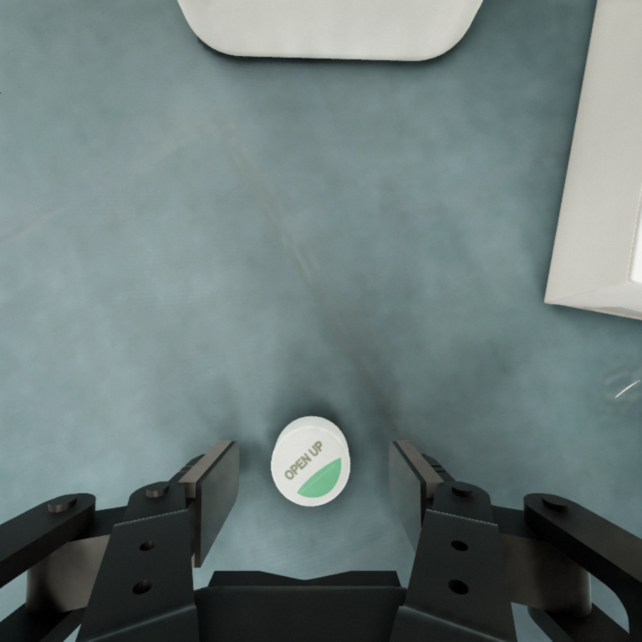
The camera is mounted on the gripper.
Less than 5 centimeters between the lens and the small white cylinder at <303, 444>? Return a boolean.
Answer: false
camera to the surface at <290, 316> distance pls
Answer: 13.7 centimeters
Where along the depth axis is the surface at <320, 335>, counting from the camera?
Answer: 13.7 centimeters
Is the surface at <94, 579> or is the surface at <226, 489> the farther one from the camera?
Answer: the surface at <226, 489>
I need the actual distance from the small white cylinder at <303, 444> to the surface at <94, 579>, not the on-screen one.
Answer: 6.8 centimeters
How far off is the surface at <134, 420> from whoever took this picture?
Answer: 13.5 centimeters
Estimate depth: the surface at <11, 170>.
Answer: 14.0 centimeters
